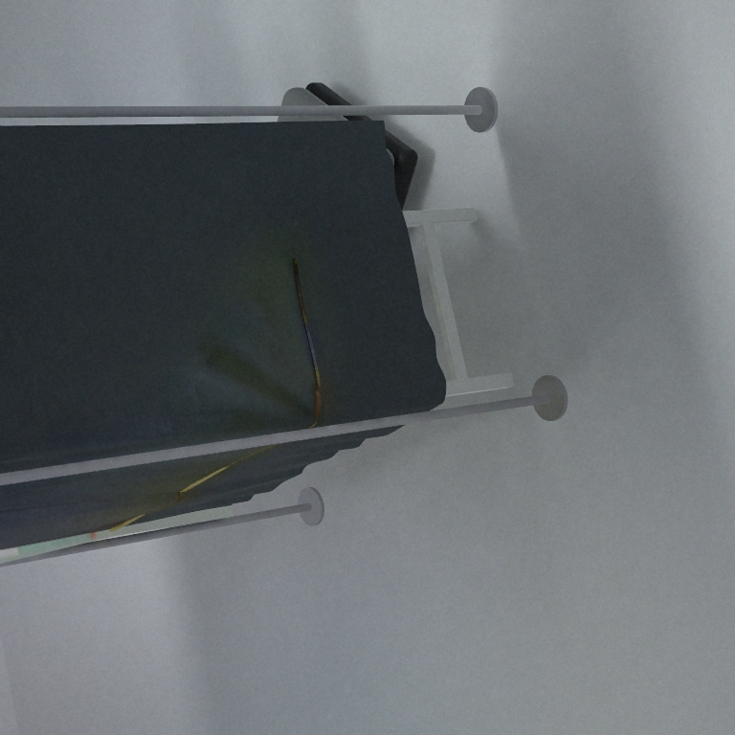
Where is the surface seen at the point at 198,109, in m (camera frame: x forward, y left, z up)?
(4.088, 0.392, 0.598)

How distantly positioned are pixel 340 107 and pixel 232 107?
0.32m

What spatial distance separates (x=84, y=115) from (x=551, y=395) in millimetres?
1422

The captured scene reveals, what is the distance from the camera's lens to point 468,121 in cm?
469.1

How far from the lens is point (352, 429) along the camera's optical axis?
413.9 centimetres

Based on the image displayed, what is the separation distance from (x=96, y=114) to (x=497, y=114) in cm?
117.7

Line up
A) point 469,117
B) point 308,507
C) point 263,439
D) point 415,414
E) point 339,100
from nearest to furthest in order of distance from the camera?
point 263,439 < point 415,414 < point 469,117 < point 339,100 < point 308,507

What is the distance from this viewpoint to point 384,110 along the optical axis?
4437 millimetres

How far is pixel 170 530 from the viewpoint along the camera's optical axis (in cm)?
508.5

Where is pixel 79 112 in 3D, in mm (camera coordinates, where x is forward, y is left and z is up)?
(3893, 635, 563)

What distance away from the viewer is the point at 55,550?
4853 mm

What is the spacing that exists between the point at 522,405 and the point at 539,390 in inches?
4.47

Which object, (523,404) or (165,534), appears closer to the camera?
(523,404)

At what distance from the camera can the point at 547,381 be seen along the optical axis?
455.1cm

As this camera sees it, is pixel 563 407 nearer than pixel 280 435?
No

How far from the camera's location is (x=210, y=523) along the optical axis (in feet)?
16.96

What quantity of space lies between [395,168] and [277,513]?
1167mm

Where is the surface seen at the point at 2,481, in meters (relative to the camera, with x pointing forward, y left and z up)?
(3.573, 0.740, -0.232)

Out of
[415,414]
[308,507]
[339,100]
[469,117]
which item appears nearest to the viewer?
[415,414]

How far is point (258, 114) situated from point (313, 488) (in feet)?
5.07

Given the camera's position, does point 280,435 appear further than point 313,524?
No

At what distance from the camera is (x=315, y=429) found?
407.6 centimetres

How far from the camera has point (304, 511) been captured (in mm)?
5396
